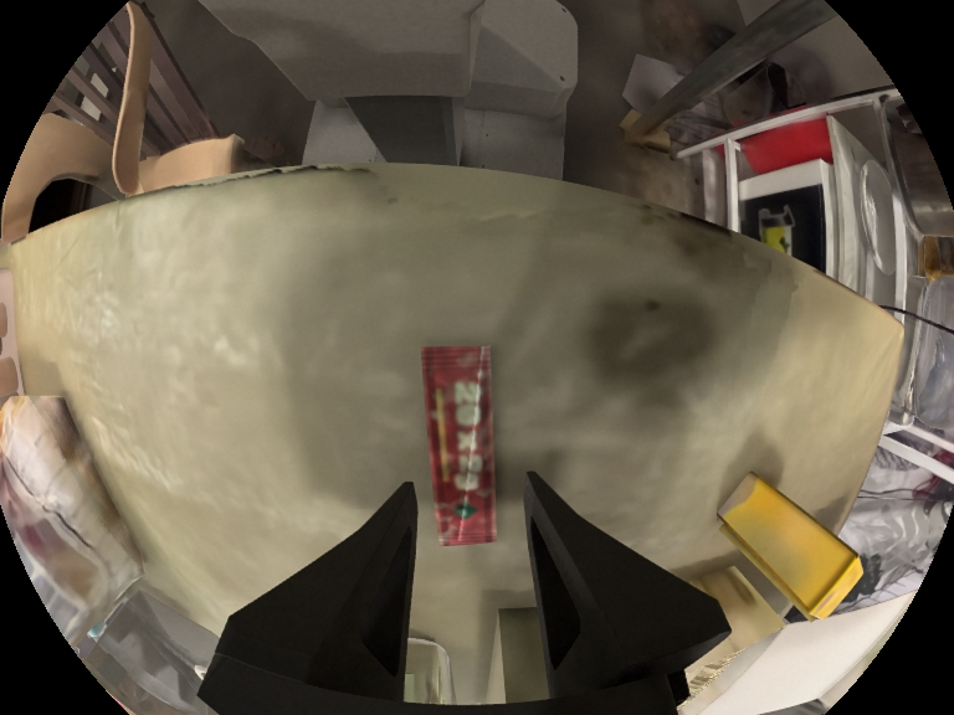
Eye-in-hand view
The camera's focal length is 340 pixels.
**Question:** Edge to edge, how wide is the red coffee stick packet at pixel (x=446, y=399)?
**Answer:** 2.4 cm

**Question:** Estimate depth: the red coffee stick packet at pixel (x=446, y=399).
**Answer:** 12.0 cm

